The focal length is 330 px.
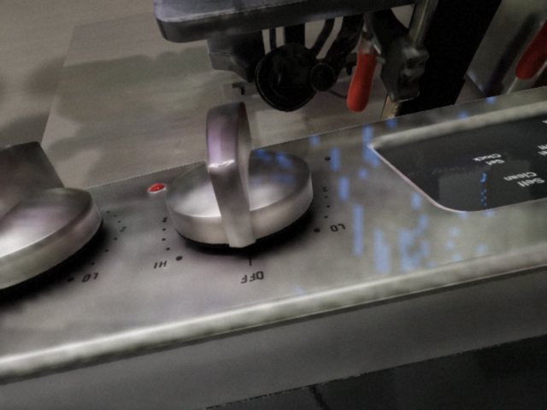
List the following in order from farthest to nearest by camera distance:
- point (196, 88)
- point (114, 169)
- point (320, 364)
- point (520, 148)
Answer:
point (196, 88)
point (114, 169)
point (520, 148)
point (320, 364)

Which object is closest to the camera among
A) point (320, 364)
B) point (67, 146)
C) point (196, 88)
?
point (320, 364)

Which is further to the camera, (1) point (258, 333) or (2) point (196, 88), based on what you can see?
(2) point (196, 88)

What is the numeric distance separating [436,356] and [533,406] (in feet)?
0.065

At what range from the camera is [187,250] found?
0.107 metres

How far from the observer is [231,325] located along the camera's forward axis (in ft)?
0.263

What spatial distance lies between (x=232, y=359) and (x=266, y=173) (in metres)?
0.054

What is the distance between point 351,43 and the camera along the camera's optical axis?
0.459m

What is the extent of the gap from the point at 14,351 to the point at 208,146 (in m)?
0.070

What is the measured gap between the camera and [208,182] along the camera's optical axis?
10.4 cm

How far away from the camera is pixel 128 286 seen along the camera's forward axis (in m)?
0.096

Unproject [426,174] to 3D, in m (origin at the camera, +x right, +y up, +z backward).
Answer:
(0.066, 0.013, -0.141)

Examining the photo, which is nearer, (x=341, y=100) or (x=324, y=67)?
(x=324, y=67)

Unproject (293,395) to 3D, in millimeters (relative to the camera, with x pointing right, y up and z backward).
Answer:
(5, -43, -74)

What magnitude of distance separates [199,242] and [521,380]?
0.087 m

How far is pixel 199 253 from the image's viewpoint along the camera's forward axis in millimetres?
104

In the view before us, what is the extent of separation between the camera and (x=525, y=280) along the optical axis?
0.083 m

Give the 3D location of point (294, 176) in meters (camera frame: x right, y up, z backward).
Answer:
(0.007, 0.009, -0.105)

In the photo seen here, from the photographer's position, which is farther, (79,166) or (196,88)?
(196,88)

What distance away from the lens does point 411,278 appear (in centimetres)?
8.2

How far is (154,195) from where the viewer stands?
0.149 metres

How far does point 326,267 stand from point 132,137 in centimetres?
154.1

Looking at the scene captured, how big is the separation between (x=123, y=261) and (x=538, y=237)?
0.397ft
